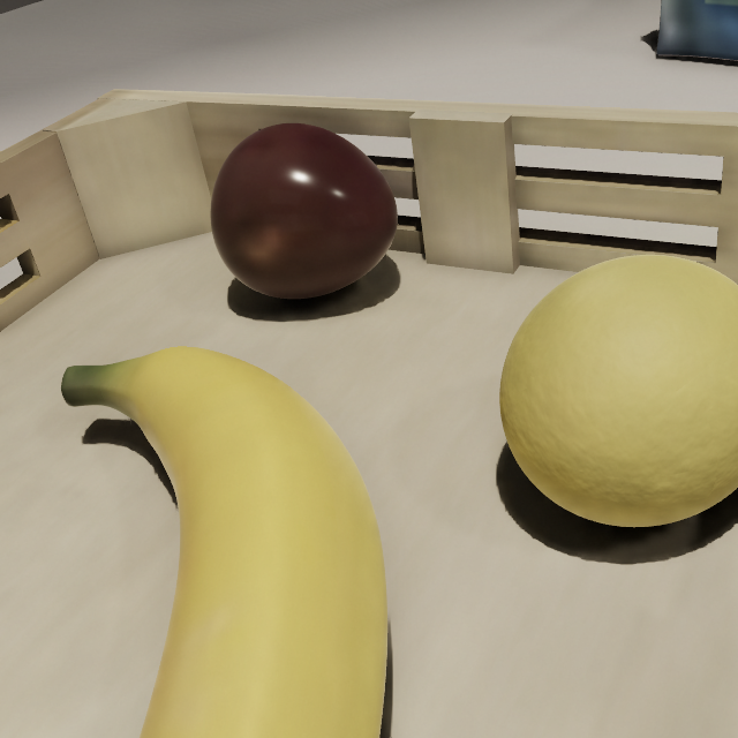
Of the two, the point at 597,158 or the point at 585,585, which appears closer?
the point at 585,585

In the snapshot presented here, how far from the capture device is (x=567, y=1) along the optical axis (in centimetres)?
54.2

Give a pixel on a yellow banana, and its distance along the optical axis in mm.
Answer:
[309,533], 155 mm

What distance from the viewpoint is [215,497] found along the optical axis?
16.7 centimetres

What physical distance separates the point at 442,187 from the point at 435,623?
143 millimetres

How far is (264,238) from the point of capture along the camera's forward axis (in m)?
0.26

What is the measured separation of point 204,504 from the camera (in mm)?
168

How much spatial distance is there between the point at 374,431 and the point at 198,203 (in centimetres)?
13.9

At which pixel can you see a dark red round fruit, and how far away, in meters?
(292, 197), 0.255 meters

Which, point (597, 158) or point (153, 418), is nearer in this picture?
point (153, 418)

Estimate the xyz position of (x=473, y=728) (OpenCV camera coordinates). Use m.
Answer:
(0.018, 0.062, 0.162)

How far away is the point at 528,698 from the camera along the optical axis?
166 millimetres

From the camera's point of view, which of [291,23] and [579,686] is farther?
[291,23]

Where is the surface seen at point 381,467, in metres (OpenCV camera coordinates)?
(0.003, 0.023, 0.221)

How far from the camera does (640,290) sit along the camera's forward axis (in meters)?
0.17

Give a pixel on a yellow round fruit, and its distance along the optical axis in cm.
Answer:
(609,340), 16.9 cm

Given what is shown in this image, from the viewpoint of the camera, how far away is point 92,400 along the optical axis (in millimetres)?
231

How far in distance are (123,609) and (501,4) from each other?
0.47 metres

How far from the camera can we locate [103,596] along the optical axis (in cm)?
20.0

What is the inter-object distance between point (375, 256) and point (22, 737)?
153 mm
